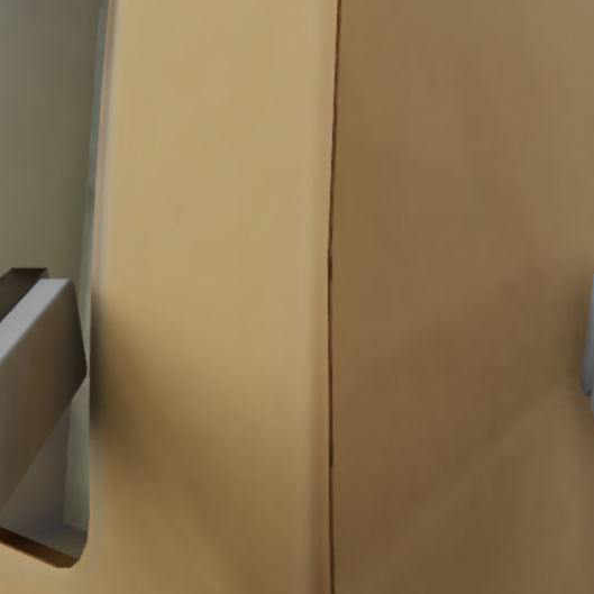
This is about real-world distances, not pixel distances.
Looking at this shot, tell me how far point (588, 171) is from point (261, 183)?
4.1 centimetres

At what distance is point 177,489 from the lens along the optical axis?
0.070 metres

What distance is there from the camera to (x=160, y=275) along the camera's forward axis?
73mm

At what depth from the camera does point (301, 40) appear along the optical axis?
6.2 centimetres

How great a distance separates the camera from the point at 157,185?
73 millimetres

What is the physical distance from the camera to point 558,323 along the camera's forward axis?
0.082 metres

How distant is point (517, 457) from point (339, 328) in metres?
0.027

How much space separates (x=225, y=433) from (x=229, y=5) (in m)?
0.035

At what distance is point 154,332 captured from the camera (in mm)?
73

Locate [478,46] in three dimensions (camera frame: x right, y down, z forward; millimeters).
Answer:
(16, -22, 72)

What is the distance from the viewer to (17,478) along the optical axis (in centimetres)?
6.8

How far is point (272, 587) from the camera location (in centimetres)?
6.2

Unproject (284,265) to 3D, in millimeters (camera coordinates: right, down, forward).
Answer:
(-1, -2, 62)

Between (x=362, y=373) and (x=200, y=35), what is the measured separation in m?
0.033

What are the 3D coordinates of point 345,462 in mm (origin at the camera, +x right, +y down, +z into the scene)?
(3, 12, 59)

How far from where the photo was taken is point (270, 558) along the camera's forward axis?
0.062 metres
